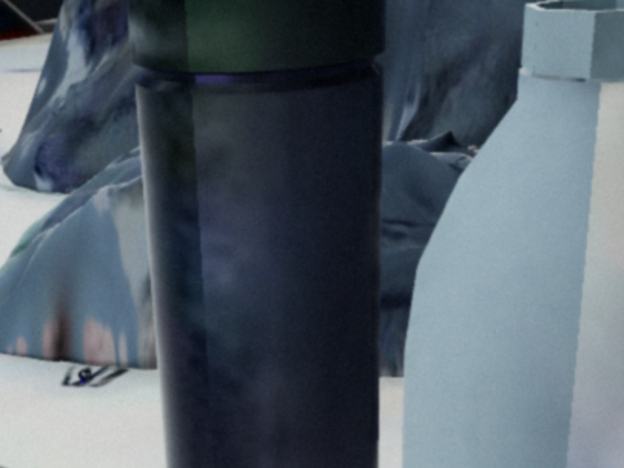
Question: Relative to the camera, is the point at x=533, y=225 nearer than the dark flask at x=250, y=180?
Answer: Yes.

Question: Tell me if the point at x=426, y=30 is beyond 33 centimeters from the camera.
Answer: Yes.

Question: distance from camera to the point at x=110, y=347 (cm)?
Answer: About 50.2 centimeters.

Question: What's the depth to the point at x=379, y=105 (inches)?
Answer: The point at x=379, y=105 sits about 9.9 inches away.

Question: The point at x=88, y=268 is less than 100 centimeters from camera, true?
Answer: Yes.

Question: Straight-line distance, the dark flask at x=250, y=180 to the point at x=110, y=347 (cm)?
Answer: approx 29.5 centimeters

